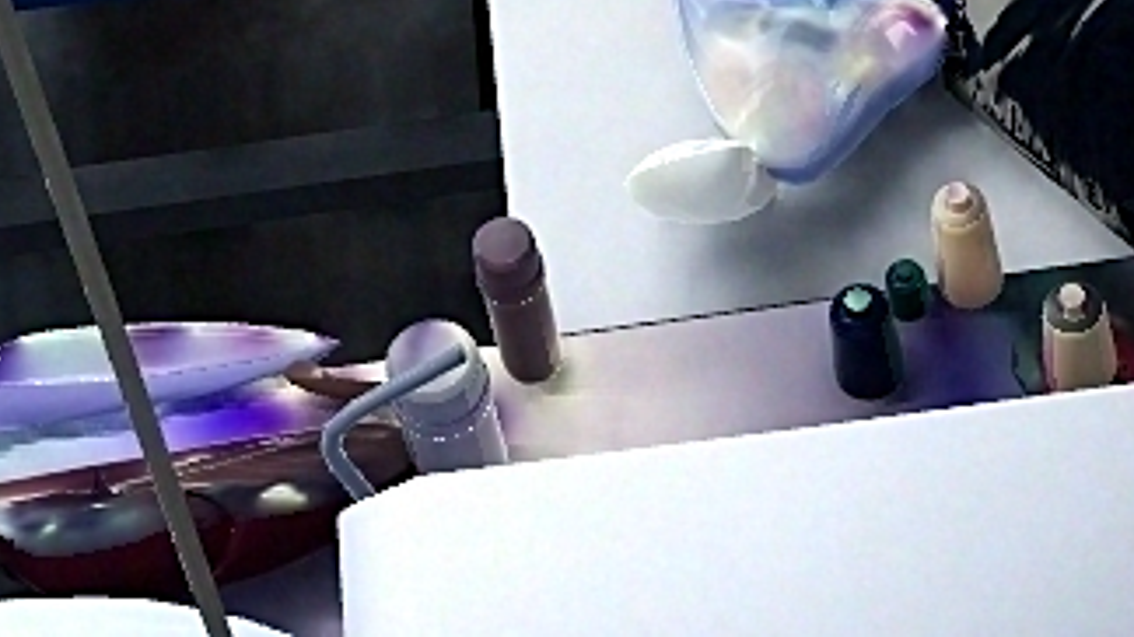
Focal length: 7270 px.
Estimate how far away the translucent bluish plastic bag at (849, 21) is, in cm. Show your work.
Actual size ~ 16.0 cm
Endpoints: (679, 41), (955, 9)
Size in pixels = sqrt((955 - 679)**2 + (41 - 9)**2) = 278 px
Depth = focal length * actual size / size in pixels = 7270 * 16.0 / 278 = 418.4 cm
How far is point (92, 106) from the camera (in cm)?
518.4
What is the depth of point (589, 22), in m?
4.31
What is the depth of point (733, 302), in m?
4.19
